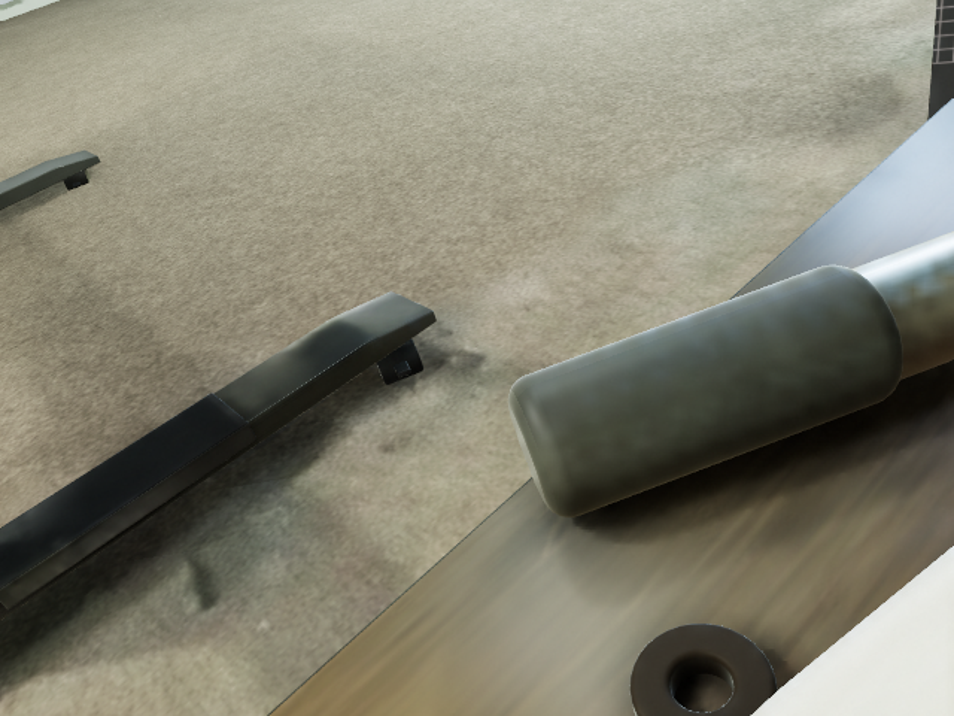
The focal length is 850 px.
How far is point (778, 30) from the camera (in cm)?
133.2
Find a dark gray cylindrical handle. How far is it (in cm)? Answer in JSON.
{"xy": [644, 404], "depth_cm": 14.8}
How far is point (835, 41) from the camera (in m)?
1.242
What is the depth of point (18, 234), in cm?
146.3
